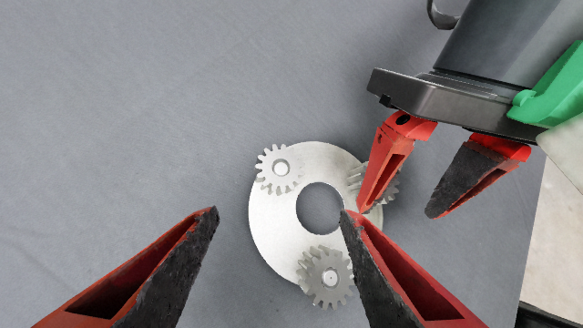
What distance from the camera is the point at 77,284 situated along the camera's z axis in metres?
0.138

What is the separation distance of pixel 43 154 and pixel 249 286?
0.197 meters

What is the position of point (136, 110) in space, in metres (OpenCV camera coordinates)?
(-0.144, -0.049, 0.178)

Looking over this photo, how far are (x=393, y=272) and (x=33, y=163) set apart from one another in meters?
0.254

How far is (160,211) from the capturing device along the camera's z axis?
16.2 centimetres

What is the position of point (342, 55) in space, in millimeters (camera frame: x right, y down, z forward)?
(69, -145, 257)

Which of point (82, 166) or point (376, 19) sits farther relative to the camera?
point (376, 19)

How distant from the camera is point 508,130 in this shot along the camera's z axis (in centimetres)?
8.9

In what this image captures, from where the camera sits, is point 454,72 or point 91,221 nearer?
point 454,72

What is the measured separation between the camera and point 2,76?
0.161m

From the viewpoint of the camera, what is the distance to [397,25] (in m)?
0.300

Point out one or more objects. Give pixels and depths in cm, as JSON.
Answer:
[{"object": "metallic planetary gear", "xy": [312, 262], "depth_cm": 14.9}]

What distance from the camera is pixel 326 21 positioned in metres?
0.266

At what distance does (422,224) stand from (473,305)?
96 mm

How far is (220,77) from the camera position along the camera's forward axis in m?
0.207

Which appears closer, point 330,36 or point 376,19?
point 330,36

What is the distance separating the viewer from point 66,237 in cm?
14.4

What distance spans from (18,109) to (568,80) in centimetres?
33.3
